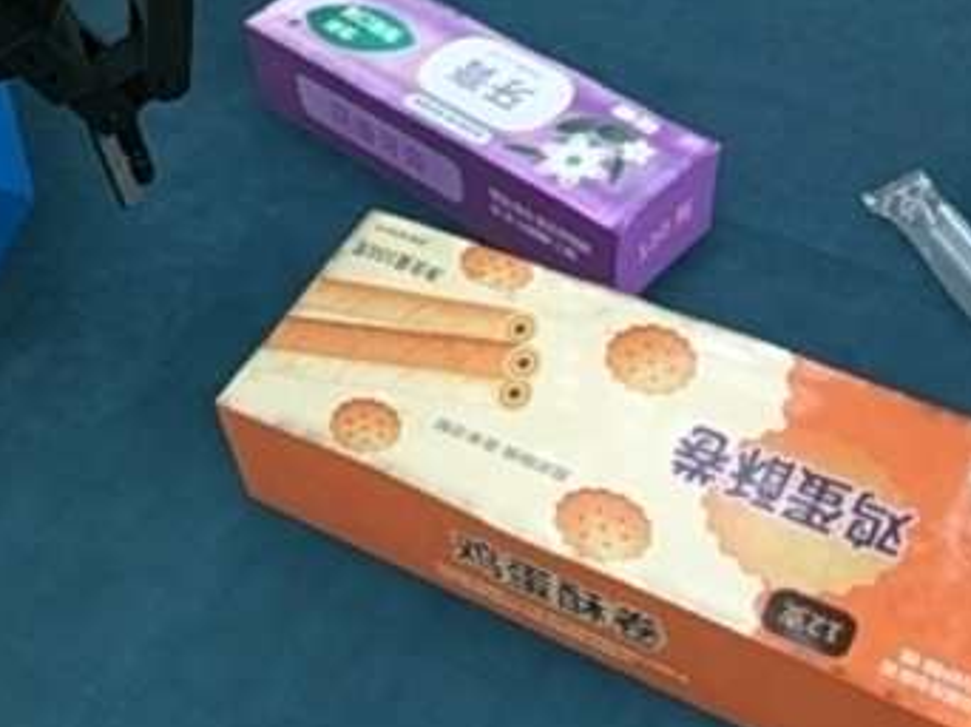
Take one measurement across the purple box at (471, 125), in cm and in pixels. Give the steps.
Actual size: about 19.3 cm
Edges: (256, 16), (695, 239)
Size in the image = sqrt((695 - 256)^2 + (239 - 16)^2) = 492 px
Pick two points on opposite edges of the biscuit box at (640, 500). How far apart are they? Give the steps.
Actual size: about 10.2 cm
Edges: (572, 647), (722, 326)
Size in the image = sqrt((722 - 572)^2 + (647 - 326)^2) = 354 px
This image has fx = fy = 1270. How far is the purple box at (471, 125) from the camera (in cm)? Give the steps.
Distance = focal length * actual size / size in the image = 1270 * 19.3 / 492 = 49.8 cm
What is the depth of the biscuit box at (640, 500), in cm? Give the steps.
Distance = focal length * actual size / size in the image = 1270 * 10.2 / 354 = 36.6 cm
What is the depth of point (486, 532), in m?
0.342
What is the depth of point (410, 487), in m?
0.347
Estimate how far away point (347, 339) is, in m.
0.380
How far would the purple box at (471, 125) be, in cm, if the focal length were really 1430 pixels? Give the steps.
Distance = focal length * actual size / size in the image = 1430 * 19.3 / 492 = 56.1 cm
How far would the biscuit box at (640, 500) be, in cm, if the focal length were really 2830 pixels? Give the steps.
Distance = focal length * actual size / size in the image = 2830 * 10.2 / 354 = 81.5 cm
